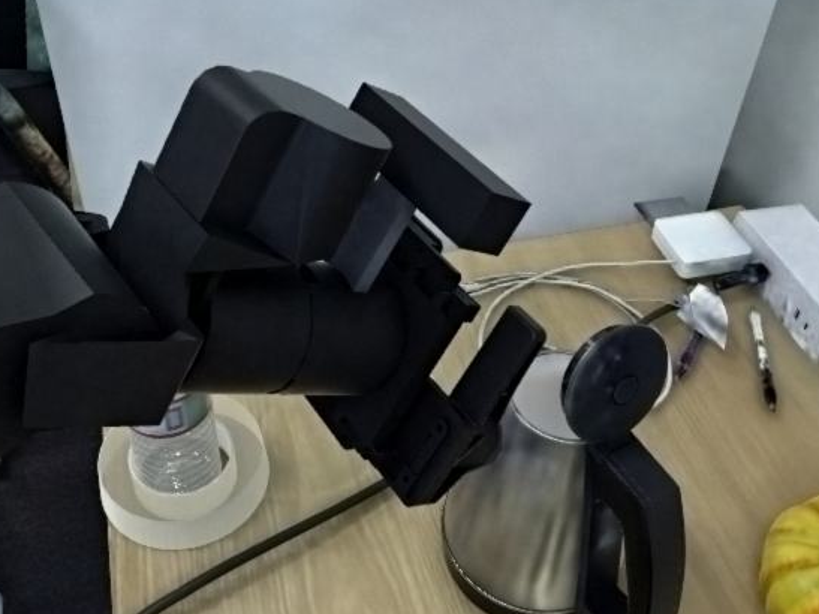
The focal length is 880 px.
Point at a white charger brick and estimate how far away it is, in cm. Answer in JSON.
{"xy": [708, 235], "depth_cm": 95.6}
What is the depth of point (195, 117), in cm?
29.4
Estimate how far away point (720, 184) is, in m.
1.256
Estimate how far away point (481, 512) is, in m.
0.601
